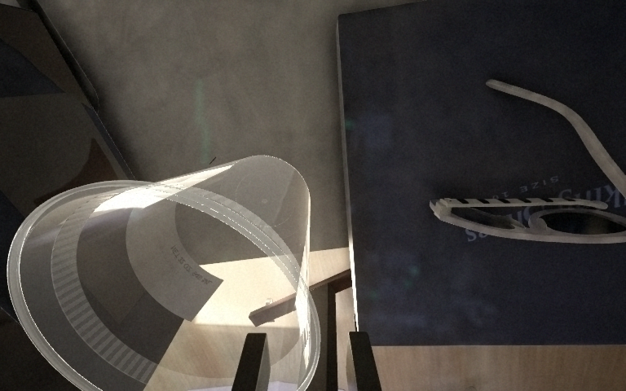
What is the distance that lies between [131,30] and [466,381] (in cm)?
156.9

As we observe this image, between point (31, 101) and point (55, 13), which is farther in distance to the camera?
point (55, 13)

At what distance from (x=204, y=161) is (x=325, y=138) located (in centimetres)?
11.0

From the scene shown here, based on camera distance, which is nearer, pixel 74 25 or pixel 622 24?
pixel 622 24

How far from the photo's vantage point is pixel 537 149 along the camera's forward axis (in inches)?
6.50

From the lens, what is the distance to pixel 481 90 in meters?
0.156

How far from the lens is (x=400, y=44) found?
15.2 cm

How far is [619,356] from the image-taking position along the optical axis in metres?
0.991

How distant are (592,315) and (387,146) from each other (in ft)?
0.741

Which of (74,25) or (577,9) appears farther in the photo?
(74,25)

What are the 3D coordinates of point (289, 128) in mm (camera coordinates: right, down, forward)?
(-19, -56, 205)

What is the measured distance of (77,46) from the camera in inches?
7.76

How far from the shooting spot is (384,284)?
212 mm

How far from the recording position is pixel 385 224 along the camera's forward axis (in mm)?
193

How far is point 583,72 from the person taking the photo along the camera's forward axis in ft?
0.487

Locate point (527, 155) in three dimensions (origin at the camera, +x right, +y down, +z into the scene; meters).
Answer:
(0.145, -0.027, 0.167)

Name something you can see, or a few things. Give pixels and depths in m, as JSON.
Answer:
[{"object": "white sunglasses", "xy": [599, 222], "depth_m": 0.156}]

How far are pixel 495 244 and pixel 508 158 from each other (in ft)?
0.222
